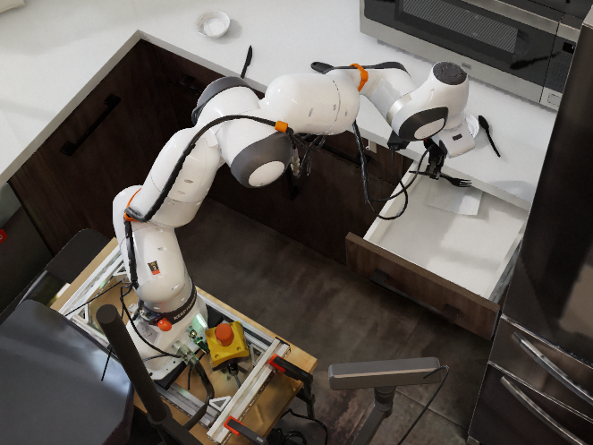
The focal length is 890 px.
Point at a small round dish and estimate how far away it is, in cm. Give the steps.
Pixel: (215, 21)
Edge pixels: (195, 24), (228, 24)
Apparent size = 228 - 195 = 33 px
True size: about 9.1 cm
Depth = focal length * true size / apparent size = 890 * 9.1 / 33 = 245.4 cm
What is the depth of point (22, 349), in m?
1.908
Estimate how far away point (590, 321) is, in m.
1.664
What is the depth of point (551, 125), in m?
2.156
